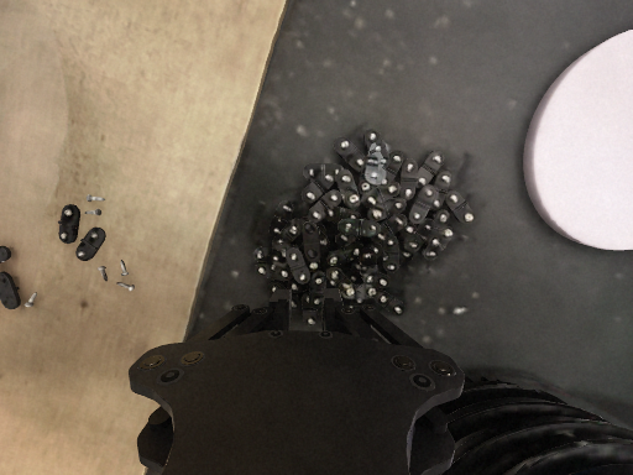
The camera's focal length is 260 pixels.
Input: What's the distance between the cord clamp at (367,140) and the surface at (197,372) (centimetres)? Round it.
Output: roughly 13 cm
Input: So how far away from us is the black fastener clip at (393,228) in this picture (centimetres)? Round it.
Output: roughly 15 cm
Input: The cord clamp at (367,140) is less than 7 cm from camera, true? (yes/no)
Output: no
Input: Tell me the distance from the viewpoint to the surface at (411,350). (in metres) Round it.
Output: roughly 0.08 m
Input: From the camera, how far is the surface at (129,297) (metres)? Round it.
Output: roughly 0.16 m
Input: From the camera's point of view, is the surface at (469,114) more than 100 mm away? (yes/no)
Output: yes
